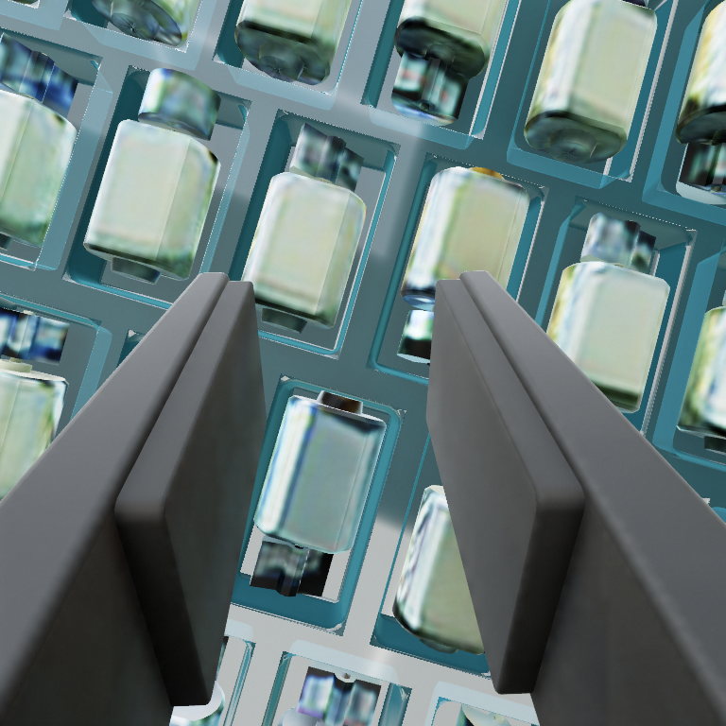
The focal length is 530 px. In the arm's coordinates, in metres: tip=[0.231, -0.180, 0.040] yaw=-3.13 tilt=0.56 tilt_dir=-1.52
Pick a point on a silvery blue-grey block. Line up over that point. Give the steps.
Silvery blue-grey block: pixel (290, 509)
Where the gripper would land: (348, 363)
Gap right in the picture ≈ -0.011 m
Gap up in the picture ≈ -0.026 m
Picture right, in the arm's axes = (cos(yaw), sin(yaw)) = (cos(-3.13), sin(-3.13)) = (-1.000, -0.012)
Picture up, in the arm's axes = (-sin(yaw), cos(yaw)) = (0.012, -1.000)
Move = gap right × picture right + gap up × picture up = -0.011 × (-1.000, -0.012) + (-0.026) × (0.012, -1.000) = (0.011, 0.026) m
Goal = tip + move = (0.231, -0.180) + (0.011, 0.026) = (0.242, -0.154) m
Length of the move = √(0.011² + 0.026²) = 0.028 m
Lined up to begin with (within 0.02 m)? 0.028 ≥ 0.02, so no
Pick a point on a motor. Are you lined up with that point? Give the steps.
Motor: pixel (305, 237)
Where the gripper would land: (348, 363)
Gap right in the picture ≈ -0.008 m
Gap up in the picture ≈ 0.024 m
Picture right, in the arm's axes = (cos(yaw), sin(yaw)) = (cos(-3.13), sin(-3.13)) = (-1.000, -0.012)
Picture up, in the arm's axes = (-sin(yaw), cos(yaw)) = (0.012, -1.000)
Move = gap right × picture right + gap up × picture up = -0.008 × (-1.000, -0.012) + 0.024 × (0.012, -1.000) = (0.008, -0.024) m
Goal = tip + move = (0.231, -0.180) + (0.008, -0.024) = (0.239, -0.204) m
Length of the move = √(0.008² + (-0.024)²) = 0.025 m
Lined up (within 0.02 m)? 0.025 ≥ 0.02, so no
